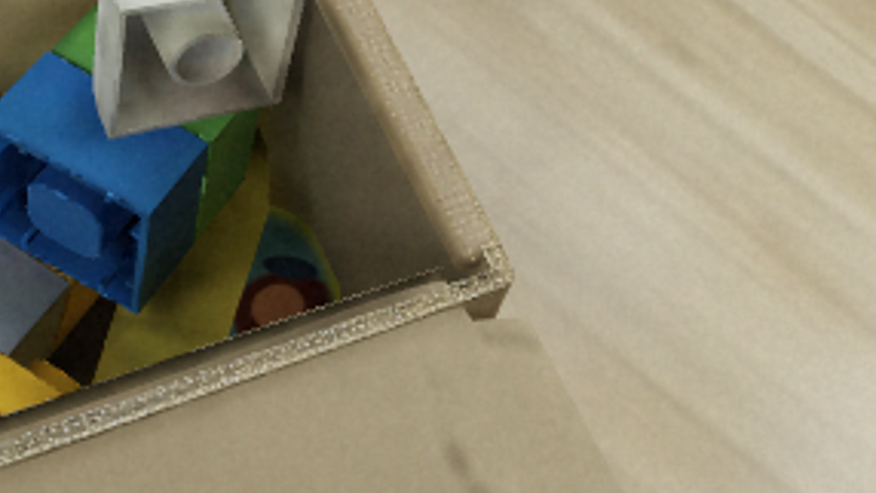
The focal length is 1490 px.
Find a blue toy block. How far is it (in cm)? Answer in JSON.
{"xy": [154, 197], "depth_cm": 24.6}
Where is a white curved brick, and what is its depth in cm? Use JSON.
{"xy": [191, 56], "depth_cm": 24.9}
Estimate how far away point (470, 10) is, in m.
0.37
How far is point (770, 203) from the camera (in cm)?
36.5
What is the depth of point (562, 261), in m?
0.34
